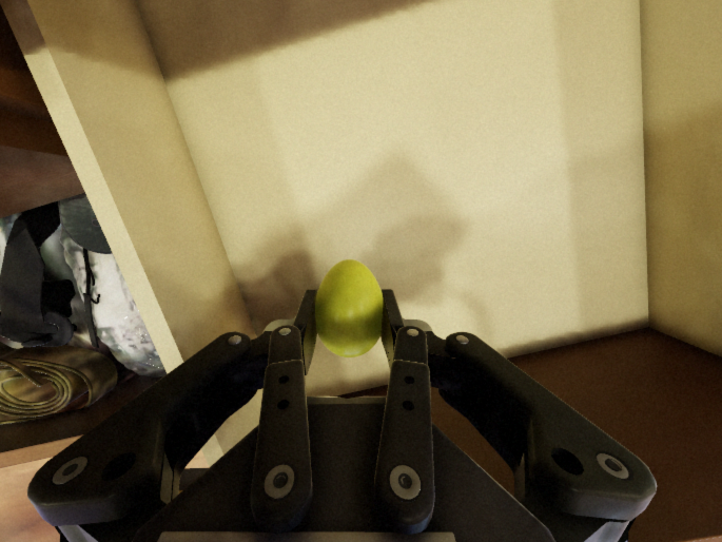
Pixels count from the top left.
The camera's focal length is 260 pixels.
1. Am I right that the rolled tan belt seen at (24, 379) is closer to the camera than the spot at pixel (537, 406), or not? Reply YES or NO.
NO
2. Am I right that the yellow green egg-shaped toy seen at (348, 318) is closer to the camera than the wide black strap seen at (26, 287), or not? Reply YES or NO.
YES
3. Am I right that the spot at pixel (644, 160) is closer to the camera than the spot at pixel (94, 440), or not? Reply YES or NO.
NO
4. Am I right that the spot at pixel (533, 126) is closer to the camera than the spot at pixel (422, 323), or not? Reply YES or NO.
NO
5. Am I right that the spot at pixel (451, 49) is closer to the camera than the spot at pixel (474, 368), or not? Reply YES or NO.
NO
